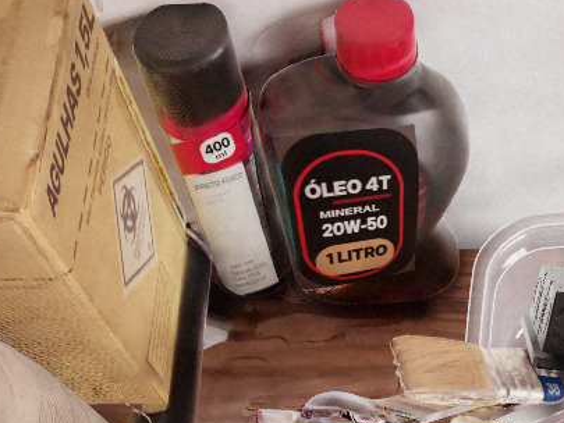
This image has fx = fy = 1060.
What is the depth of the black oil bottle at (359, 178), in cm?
63.4
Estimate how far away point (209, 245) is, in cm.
71.0
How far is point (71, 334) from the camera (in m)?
0.560
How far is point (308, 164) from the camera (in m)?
0.607
